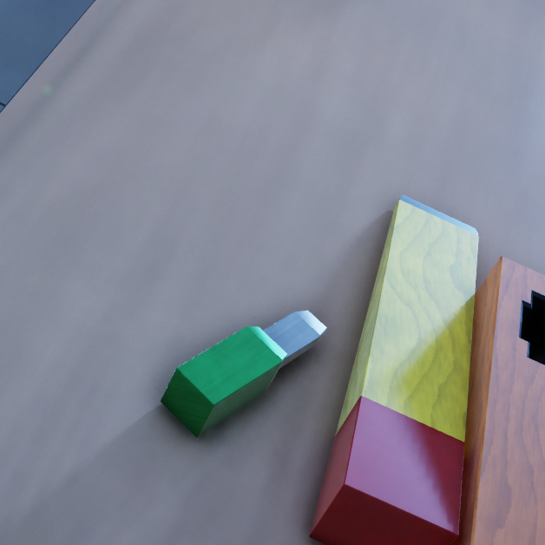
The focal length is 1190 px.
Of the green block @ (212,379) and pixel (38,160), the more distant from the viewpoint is pixel (38,160).
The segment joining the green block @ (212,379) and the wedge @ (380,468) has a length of 1.6 in.
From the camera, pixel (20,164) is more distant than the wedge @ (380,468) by 2.1 in.
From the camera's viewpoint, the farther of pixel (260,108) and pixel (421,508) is pixel (260,108).
